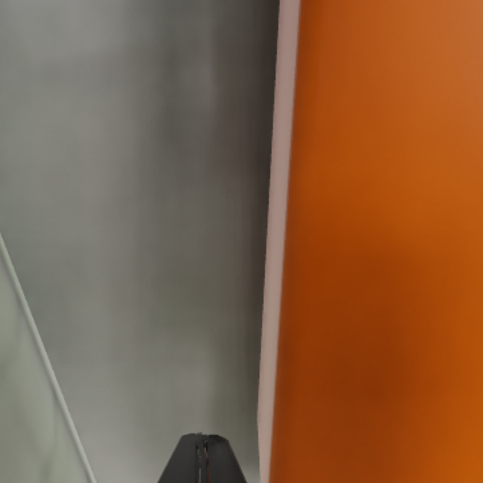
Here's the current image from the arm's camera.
Do you know how far the fingertips are from the point at (105, 55)?
Answer:
~9.9cm
